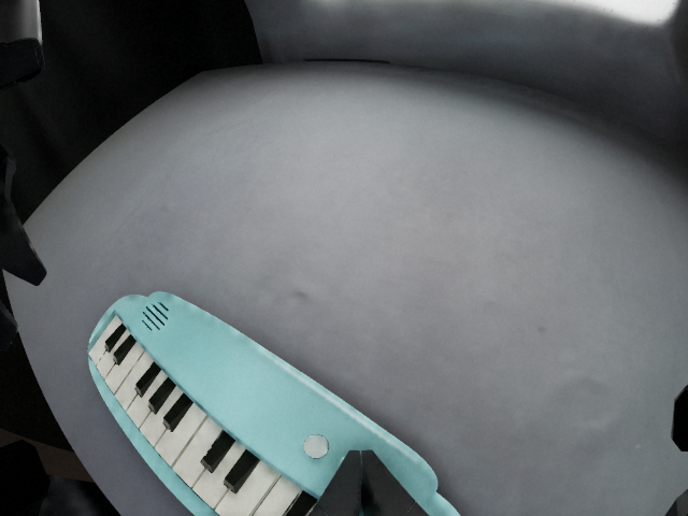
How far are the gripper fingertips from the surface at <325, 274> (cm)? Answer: 11.5 centimeters
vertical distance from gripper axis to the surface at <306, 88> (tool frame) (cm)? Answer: up: 28.3 centimeters
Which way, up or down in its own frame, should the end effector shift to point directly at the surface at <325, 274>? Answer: up
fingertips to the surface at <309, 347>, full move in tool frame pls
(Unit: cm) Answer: left: 2.5 centimeters, then up: 1.9 centimeters, then forward: 6.8 centimeters
